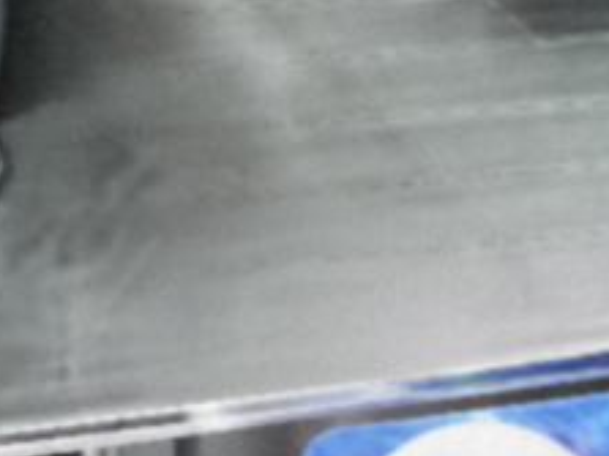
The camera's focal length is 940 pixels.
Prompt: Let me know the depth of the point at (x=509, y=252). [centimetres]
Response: 17.4 centimetres

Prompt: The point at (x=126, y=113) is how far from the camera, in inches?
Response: 8.0 inches

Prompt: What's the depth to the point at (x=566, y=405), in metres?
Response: 0.168 metres

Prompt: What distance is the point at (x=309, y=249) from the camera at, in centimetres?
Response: 18.2 centimetres

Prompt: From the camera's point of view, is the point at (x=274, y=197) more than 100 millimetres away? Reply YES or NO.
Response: YES

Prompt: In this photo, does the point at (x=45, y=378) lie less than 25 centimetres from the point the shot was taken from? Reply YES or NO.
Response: YES

